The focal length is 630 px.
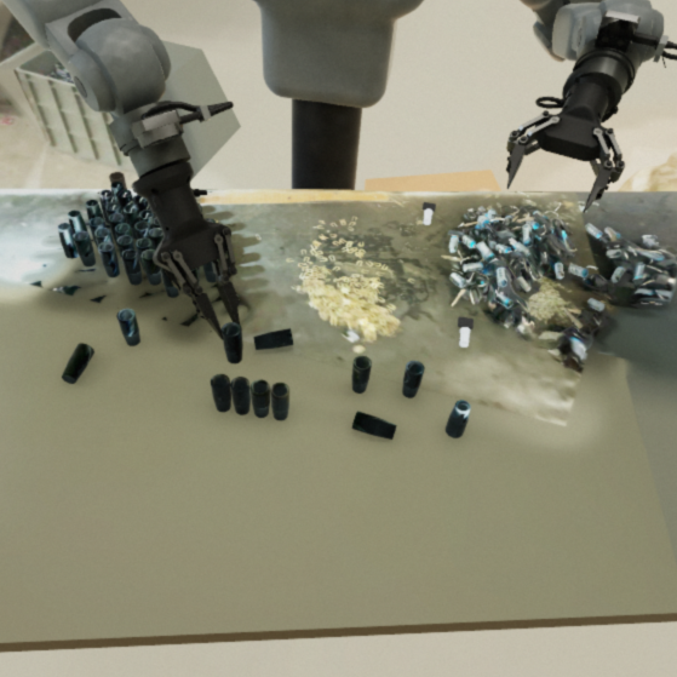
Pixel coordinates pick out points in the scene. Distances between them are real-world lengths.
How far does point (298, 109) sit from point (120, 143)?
1.691 ft

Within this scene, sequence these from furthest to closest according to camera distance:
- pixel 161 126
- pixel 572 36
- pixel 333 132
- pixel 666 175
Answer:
1. pixel 666 175
2. pixel 333 132
3. pixel 572 36
4. pixel 161 126

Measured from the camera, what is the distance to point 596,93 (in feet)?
2.55

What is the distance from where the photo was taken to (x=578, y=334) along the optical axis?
0.91 meters

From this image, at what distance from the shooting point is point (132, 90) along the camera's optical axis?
657mm

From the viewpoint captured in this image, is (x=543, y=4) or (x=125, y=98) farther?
(x=543, y=4)

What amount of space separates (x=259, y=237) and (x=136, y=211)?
19.5 cm

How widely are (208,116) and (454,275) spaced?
0.46m

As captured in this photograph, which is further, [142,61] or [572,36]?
[572,36]

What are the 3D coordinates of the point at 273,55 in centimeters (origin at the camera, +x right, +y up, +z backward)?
(-10.6, 45.9, -103.3)

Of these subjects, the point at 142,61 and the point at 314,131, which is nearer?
the point at 142,61

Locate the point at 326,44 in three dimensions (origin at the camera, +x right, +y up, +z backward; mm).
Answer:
(-19, 462, -1004)

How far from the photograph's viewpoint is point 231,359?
76.6 centimetres

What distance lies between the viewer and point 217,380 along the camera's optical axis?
0.78m

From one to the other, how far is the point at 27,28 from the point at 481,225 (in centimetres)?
70.4

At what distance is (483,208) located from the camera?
1.10 m

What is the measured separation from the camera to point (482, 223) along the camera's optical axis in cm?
104.3

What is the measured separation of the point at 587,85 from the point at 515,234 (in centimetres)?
27.4

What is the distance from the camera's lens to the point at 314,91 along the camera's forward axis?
106.4 cm

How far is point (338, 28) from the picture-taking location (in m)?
0.98

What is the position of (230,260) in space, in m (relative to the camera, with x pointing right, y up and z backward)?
(-0.125, 0.090, -0.730)

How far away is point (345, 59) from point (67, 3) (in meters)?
0.47

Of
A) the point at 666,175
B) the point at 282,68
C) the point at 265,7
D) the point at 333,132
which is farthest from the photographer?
the point at 666,175
